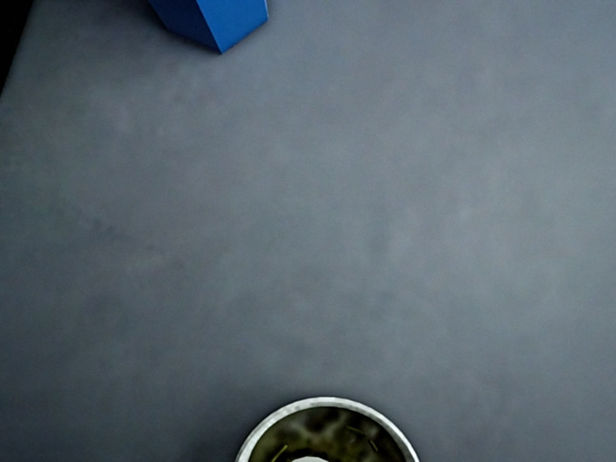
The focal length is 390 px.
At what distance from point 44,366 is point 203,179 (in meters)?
0.068

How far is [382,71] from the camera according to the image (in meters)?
0.112

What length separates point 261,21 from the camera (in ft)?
0.365

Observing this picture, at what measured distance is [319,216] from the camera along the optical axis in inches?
4.34

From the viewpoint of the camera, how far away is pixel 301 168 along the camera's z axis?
0.111m

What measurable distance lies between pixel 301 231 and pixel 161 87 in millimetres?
58

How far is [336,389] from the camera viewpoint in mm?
107

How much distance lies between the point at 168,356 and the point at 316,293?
45mm

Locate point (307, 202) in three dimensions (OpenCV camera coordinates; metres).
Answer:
(0.000, -0.008, 0.110)

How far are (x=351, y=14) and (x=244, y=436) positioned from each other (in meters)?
0.122

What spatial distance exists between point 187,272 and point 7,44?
0.269ft

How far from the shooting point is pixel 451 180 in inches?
4.32

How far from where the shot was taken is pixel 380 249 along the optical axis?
10.9 cm

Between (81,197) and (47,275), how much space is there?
24 mm

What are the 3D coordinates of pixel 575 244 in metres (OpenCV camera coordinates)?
(0.073, 0.004, 0.108)

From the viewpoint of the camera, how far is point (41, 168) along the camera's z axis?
11.3 cm

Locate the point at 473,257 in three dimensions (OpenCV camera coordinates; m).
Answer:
(0.046, 0.007, 0.109)

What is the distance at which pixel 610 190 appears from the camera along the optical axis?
0.109 m
